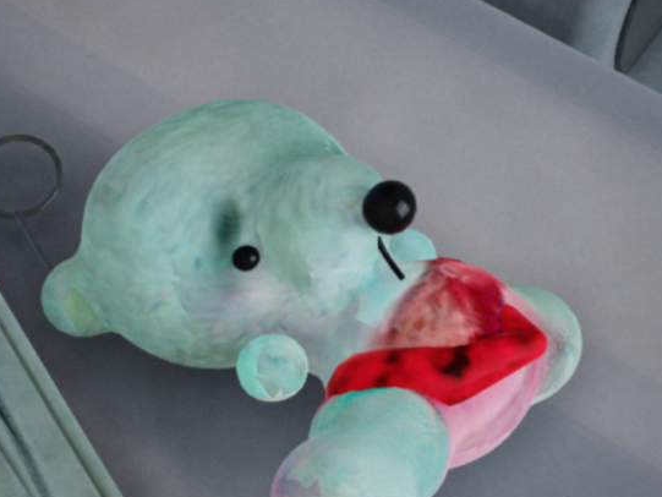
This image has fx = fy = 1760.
If I'm looking through this camera, how far away is the turquoise plush bear at pixel (455,361), in cm? Round it.
32
If I'm looking through this camera, how far away is the spot at pixel (378,213), in cm? Round it.
32
How much distance separates the camera from the spot at pixel (296,271), in cm? Round it.
33
Could you figure out which of the spot at pixel (550,14) and the spot at pixel (447,337) is farther away?
spot at pixel (550,14)
